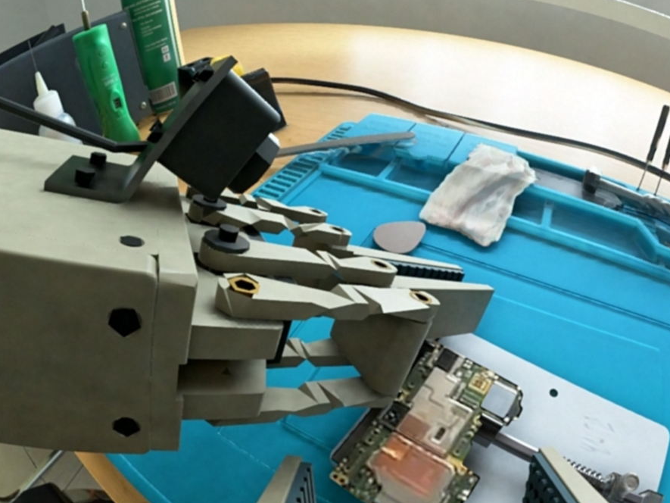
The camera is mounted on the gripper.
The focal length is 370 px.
**how far should the hand go to the side and up or down to be in front of the white cloth at (462, 195)
No need to be exact.**
4 centimetres right, 9 centimetres up

**How far should the fingers shift up or down, in the wrist frame, to be in line with the pry pick at (406, 239)? No need to be exact.**
7 centimetres up

**Which is the closer one to the gripper tips, the phone motherboard at (385, 470) or the black cable at (411, 105)?**
the phone motherboard

**Is the spot at pixel (266, 430) located on the left relative to the gripper in this image? Return a boolean.**
true

**fingers to the spot at pixel (400, 199) how far
No need to be exact.**
18 centimetres

**Would the hand remain short of the white cloth at (462, 195) following a 31 centimetres forward move along its axis? Return a boolean.**
false

